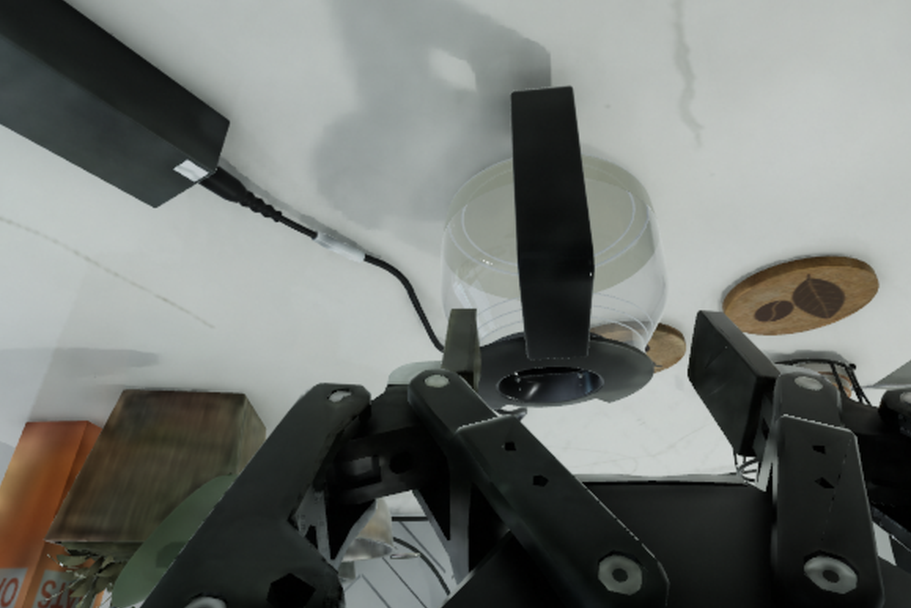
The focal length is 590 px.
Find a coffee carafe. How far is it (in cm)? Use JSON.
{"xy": [532, 279], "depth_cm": 19.9}
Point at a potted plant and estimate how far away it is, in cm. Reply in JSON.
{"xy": [139, 507], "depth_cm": 49.3}
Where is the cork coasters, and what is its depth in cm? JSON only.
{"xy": [848, 284], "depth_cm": 39.0}
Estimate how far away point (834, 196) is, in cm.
32.6
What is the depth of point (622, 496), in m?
0.094
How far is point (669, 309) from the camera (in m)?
0.435
